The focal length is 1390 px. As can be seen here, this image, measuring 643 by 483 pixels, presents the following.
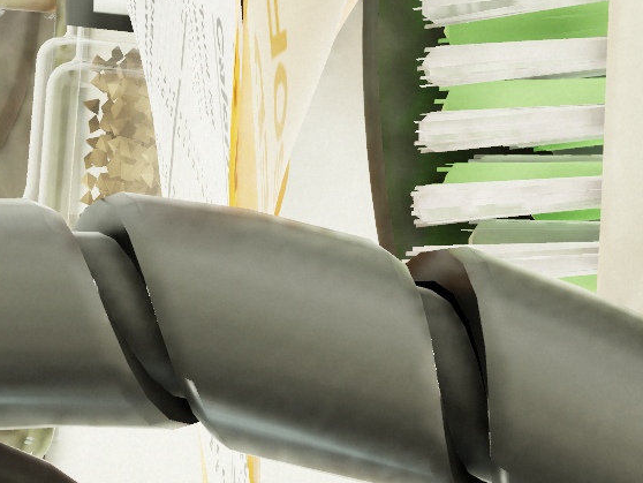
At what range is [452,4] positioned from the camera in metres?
0.129

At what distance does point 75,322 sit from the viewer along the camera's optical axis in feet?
0.185

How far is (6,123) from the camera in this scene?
0.378m

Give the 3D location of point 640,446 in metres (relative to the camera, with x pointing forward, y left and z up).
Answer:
(0.054, -0.012, -0.008)

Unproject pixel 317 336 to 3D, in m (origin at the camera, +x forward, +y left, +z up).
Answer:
(0.056, 0.000, -0.004)

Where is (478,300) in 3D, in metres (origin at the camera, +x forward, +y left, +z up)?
(0.057, -0.006, -0.002)

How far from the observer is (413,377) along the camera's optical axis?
0.056 metres

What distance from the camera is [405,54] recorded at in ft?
0.499

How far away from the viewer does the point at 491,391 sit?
0.055 metres

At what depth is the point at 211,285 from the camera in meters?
0.056

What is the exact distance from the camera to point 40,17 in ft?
1.202

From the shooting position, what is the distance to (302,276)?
0.187 feet
